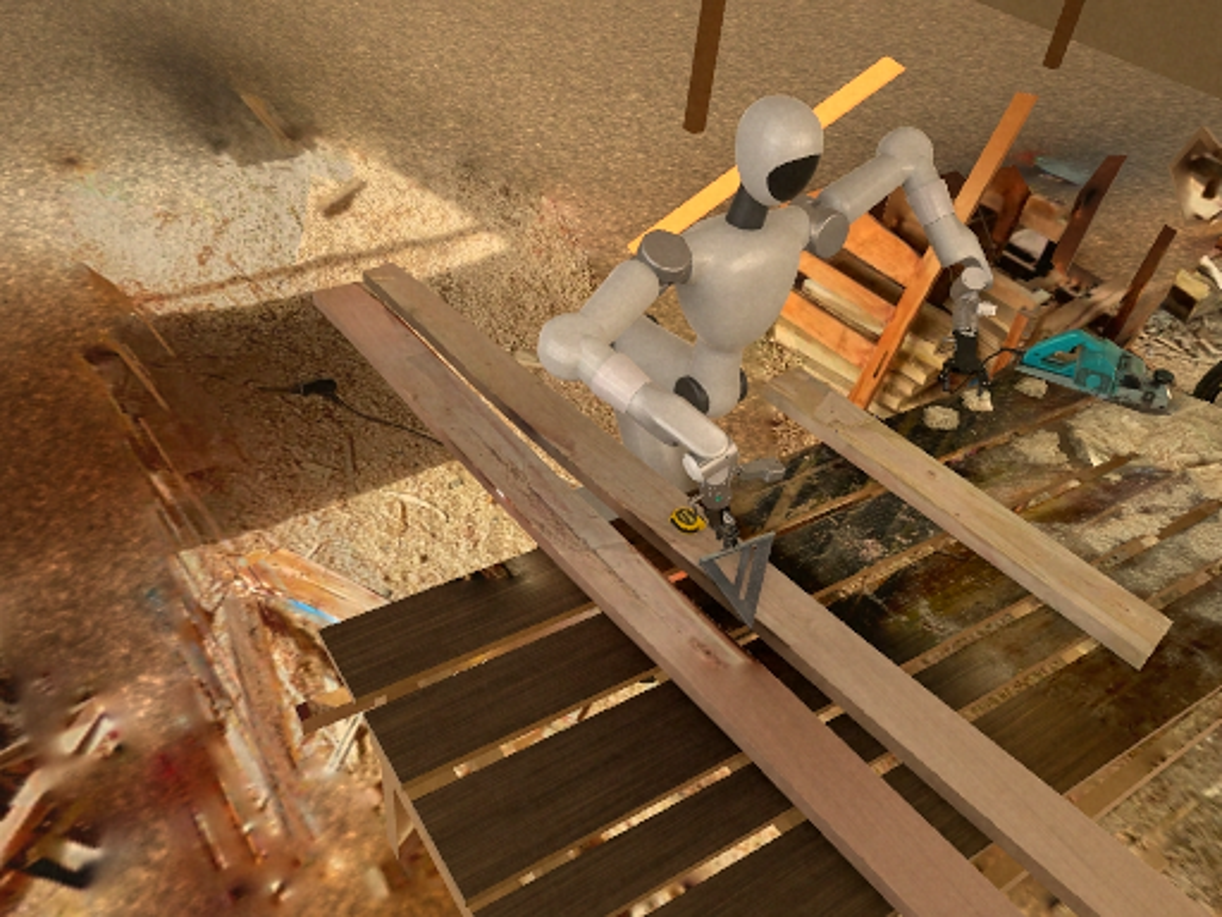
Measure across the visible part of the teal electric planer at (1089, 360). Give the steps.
True size ≈ 14.6 cm
Opposite edges: (1079, 389), (1098, 337)
Size in the image = √((1098 - 1079)² + (389 - 337)²) = 55 px
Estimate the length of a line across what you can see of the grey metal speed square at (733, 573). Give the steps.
True size ≈ 12.2 cm
Opposite edges: (701, 566), (763, 581)
Size in the image = √((763 - 701)² + (581 - 566)²) = 64 px
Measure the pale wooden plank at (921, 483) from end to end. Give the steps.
True size ≈ 100.5 cm
Opposite edges: (771, 379), (1155, 645)
Size in the image = √((1155 - 771)² + (645 - 379)²) = 467 px
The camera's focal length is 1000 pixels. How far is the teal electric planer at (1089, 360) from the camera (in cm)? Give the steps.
Distance from the camera = focal length × true size / size in the image = 1000 × 14.6 / 55 = 265.5 cm
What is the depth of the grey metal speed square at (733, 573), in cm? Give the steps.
Distance from the camera = focal length × true size / size in the image = 1000 × 12.2 / 64 = 190.6 cm
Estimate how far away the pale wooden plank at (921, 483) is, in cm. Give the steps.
Distance from the camera = focal length × true size / size in the image = 1000 × 100.5 / 467 = 215.2 cm
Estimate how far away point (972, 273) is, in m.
2.276
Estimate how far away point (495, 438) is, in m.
2.203
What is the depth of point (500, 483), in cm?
209.3
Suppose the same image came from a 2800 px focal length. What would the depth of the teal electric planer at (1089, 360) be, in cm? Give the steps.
Distance from the camera = focal length × true size / size in the image = 2800 × 14.6 / 55 = 743.3 cm
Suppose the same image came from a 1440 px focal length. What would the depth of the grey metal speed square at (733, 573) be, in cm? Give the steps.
Distance from the camera = focal length × true size / size in the image = 1440 × 12.2 / 64 = 274.5 cm
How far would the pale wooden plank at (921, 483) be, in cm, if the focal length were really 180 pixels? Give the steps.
Distance from the camera = focal length × true size / size in the image = 180 × 100.5 / 467 = 38.7 cm
